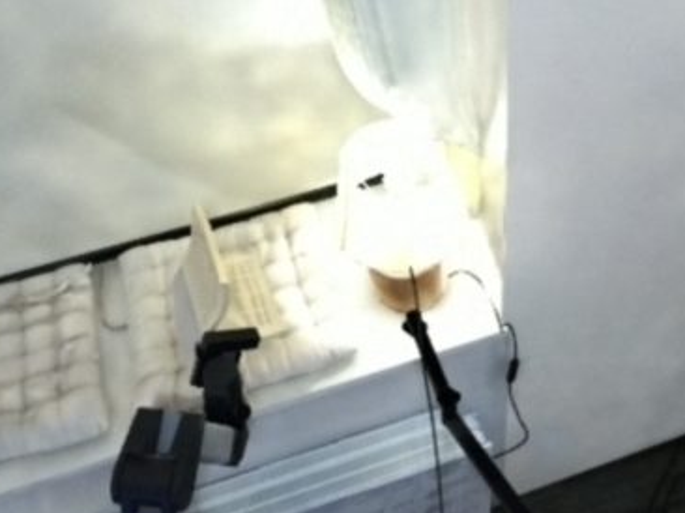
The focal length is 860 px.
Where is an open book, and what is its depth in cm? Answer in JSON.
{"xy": [203, 270], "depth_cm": 156.5}
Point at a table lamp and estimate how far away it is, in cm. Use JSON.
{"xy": [408, 233], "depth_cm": 152.2}
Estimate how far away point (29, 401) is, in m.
1.58
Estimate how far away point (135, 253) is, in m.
1.82
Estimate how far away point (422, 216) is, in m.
1.51
